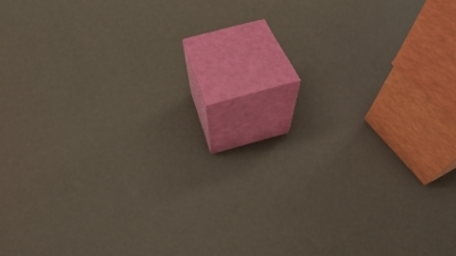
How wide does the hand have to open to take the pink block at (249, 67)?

7.4 centimetres

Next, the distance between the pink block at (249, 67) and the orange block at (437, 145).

12.4 centimetres

